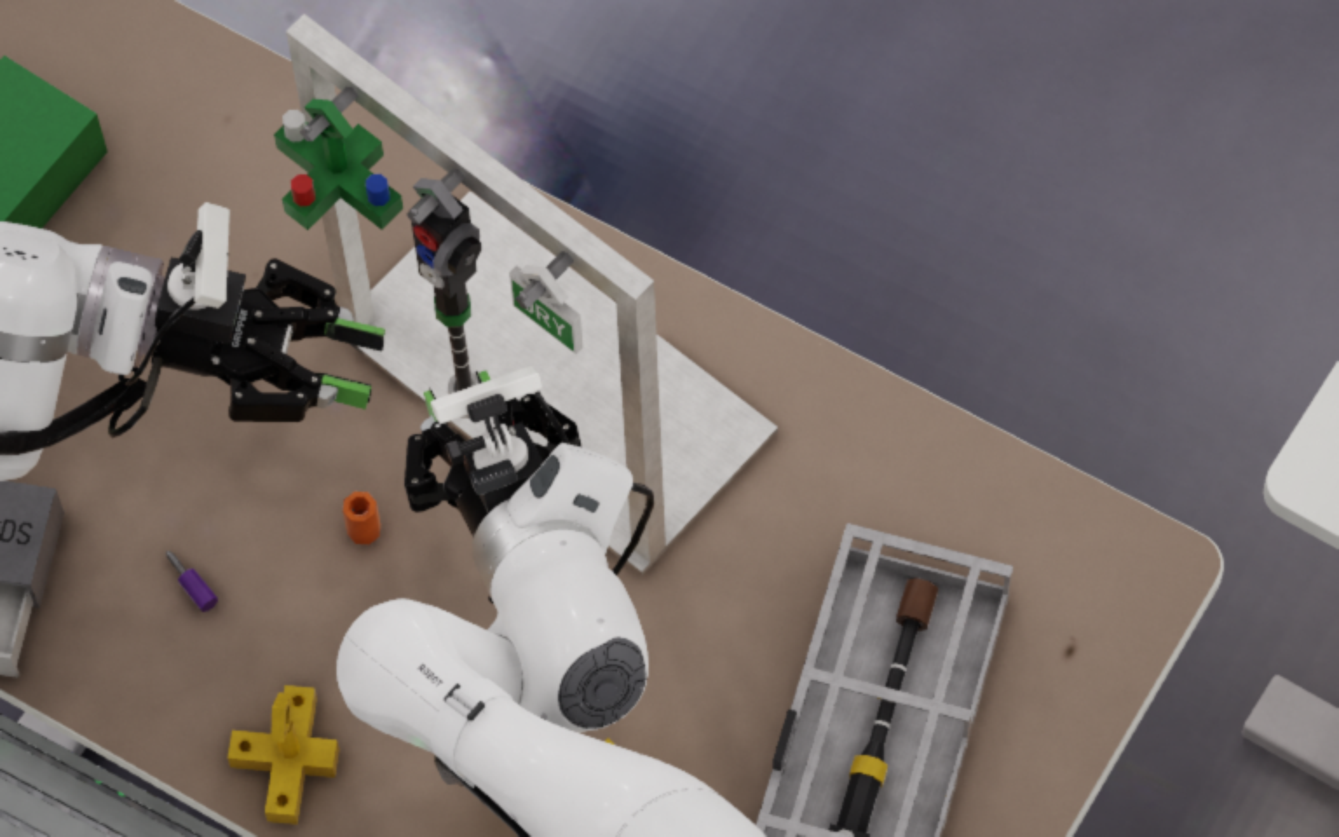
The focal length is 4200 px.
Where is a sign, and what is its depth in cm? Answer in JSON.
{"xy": [558, 313], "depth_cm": 300.9}
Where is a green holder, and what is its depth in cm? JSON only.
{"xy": [337, 154], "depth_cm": 309.5}
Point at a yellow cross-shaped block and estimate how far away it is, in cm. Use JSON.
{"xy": [304, 755], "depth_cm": 331.0}
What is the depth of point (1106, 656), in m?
3.358
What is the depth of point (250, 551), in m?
3.410
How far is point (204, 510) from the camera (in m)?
3.427
